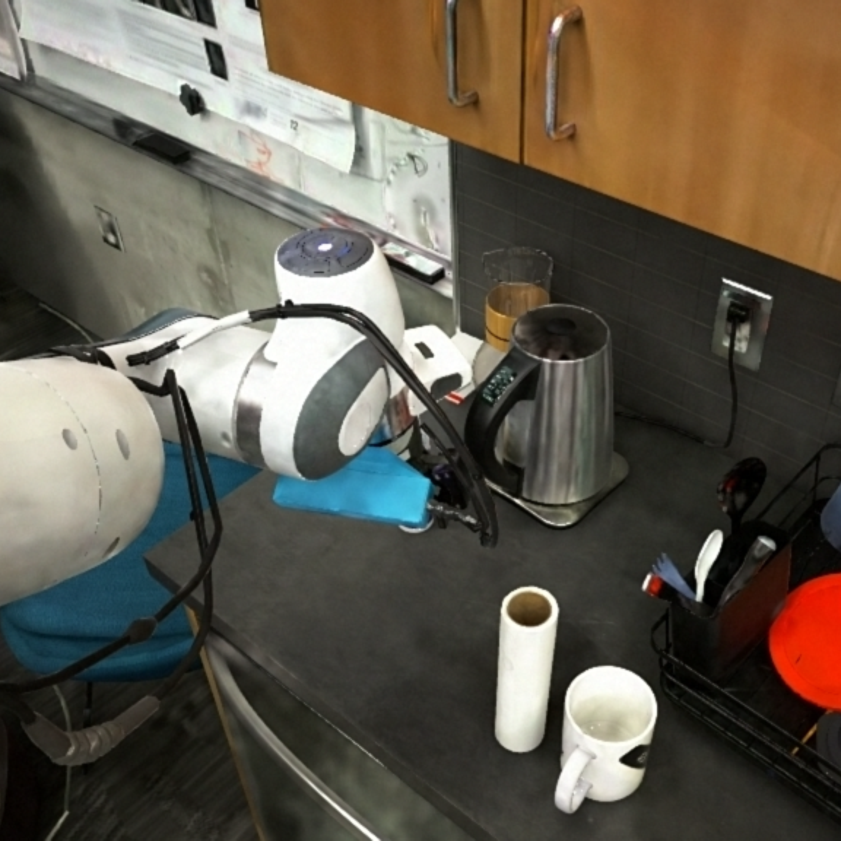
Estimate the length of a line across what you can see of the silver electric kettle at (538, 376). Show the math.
Physical size ≈ 25.0 cm
Edge pixels: (538, 306), (538, 504)
Size in pixels = 504 - 306 = 198 px
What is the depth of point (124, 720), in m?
0.442
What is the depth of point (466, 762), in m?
1.013
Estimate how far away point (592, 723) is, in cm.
103.4
